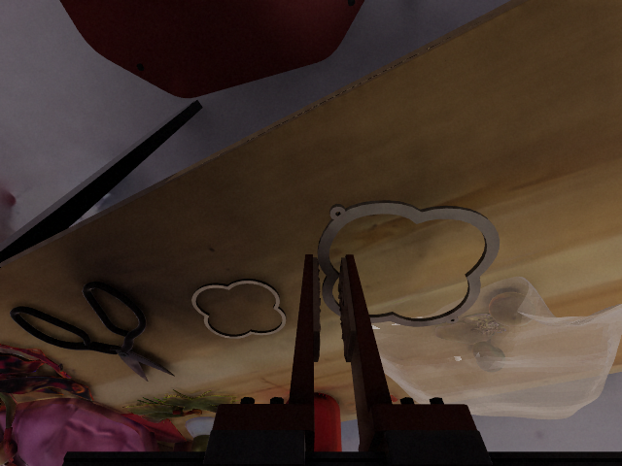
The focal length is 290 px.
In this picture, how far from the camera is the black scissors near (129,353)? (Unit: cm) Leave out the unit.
27.8
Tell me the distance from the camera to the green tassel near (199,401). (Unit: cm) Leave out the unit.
35.0
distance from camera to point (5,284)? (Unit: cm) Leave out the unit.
22.9
